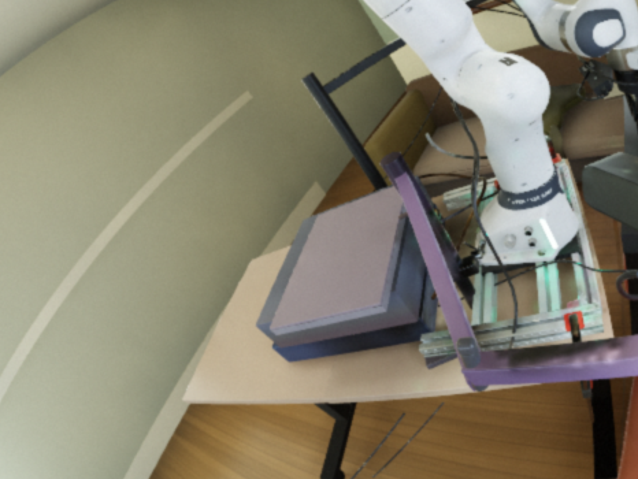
Please determine how far apart the flat rectangular box seen at (x=318, y=288) and the dark blue box seen at (x=308, y=349) are. Answer in a sentence.

Taking depth into account, the flat rectangular box seen at (x=318, y=288) and the dark blue box seen at (x=308, y=349) are 199 mm apart.

What's the z-distance of the flat rectangular box seen at (x=318, y=288) from the camera? Answer in a sentence.

The camera is separated from the flat rectangular box seen at (x=318, y=288) by 786 mm.

depth of the dark blue box seen at (x=308, y=349)
Answer in a sentence.

The camera depth at the dark blue box seen at (x=308, y=349) is 905 mm.

Which is further into the scene, the spot at (x=447, y=289) or the spot at (x=310, y=405)? Answer in a sentence.

From the camera's viewpoint, the farther of the spot at (x=447, y=289) and the spot at (x=310, y=405) is the spot at (x=310, y=405).

Can you tell me which is farther away, the spot at (x=236, y=334) or the spot at (x=603, y=25)? Answer in a sentence.

Checking the spot at (x=236, y=334) against the spot at (x=603, y=25), the farther from the camera turns out to be the spot at (x=236, y=334).

I need to know which is nearer the camera, the spot at (x=586, y=349) or the spot at (x=341, y=437). Answer in a sentence.

Comparing the spot at (x=586, y=349) and the spot at (x=341, y=437), the smaller distance from the camera belongs to the spot at (x=586, y=349).

distance from camera to the spot at (x=442, y=170)? Answer in a sentence.

Seen from the camera, the spot at (x=442, y=170) lies at a depth of 2097 mm.

